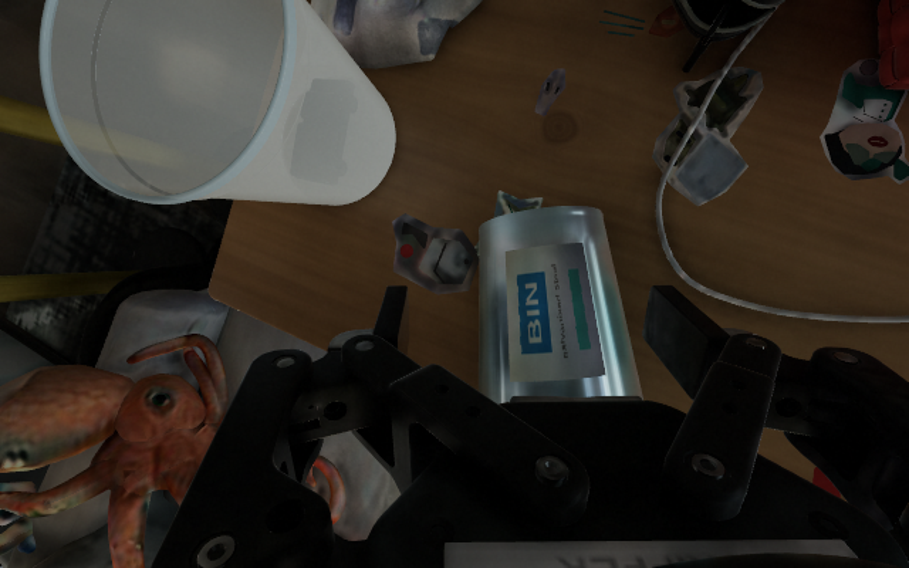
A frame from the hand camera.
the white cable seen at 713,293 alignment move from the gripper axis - Right: 111 millimeters and down: 25 millimeters.
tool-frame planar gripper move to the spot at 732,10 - Right: 117 millimeters and up: 108 millimeters.
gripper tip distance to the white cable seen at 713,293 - 124 millimeters.
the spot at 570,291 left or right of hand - Right.
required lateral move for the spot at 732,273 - Right.
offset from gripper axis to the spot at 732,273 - Right: 129 millimeters and down: 20 millimeters.
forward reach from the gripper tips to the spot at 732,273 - 66 millimeters.
